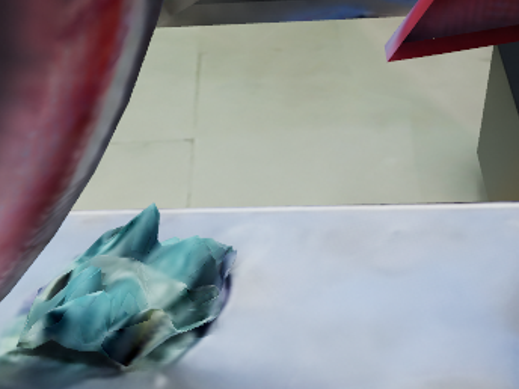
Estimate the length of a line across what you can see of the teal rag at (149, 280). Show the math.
True size ≈ 11.6 cm
Edges: (52, 340), (215, 241)
Size in the image = √((215 − 52)² + (340 − 241)²) = 191 px
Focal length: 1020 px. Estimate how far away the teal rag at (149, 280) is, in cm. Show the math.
Depth = focal length × true size ÷ size in the image = 1020 × 11.6 ÷ 191 = 61.9 cm
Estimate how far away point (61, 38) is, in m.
0.351
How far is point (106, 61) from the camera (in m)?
0.369
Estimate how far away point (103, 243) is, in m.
0.617
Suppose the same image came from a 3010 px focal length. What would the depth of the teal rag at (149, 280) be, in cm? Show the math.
Depth = focal length × true size ÷ size in the image = 3010 × 11.6 ÷ 191 = 182.8 cm
